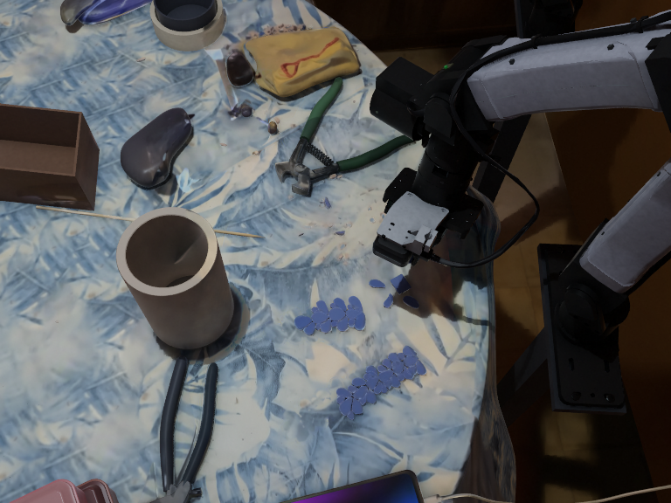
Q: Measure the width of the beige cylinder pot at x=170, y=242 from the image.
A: about 9.7 cm
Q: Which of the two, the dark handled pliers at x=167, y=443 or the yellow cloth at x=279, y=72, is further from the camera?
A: the yellow cloth
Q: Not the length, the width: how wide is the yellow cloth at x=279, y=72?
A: about 14.1 cm
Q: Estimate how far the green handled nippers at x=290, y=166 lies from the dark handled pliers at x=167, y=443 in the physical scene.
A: about 38.1 cm
